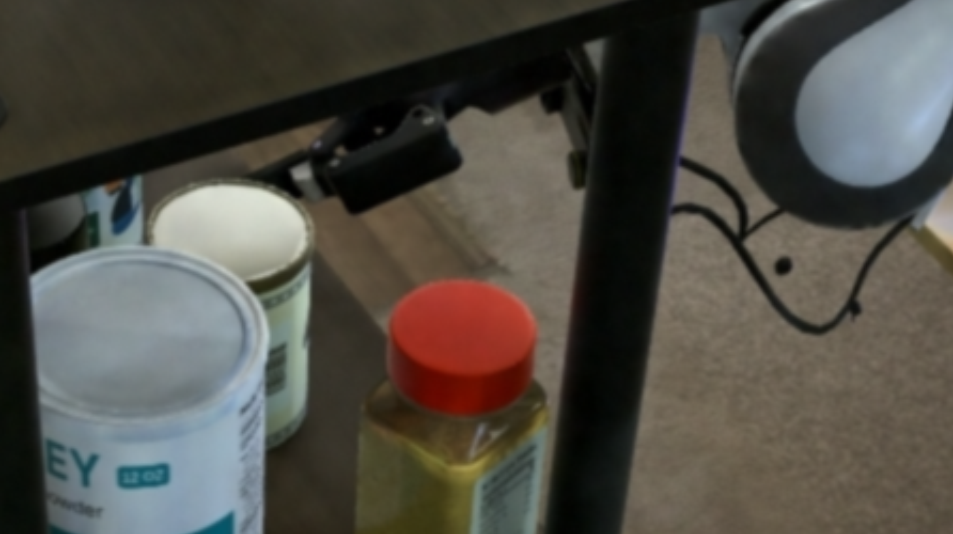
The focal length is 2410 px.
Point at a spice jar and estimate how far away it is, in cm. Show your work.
Location: (424, 466)
Edges: (356, 510), (538, 518)
Size in pixels = sqrt((538 - 356)**2 + (518 - 510)**2) = 182 px
True size ~ 7.3 cm
Depth = focal length * true size / size in pixels = 2410 * 7.3 / 182 = 96.7 cm
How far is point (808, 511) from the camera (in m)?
2.485
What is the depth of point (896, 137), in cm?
100.9
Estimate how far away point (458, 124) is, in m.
2.999
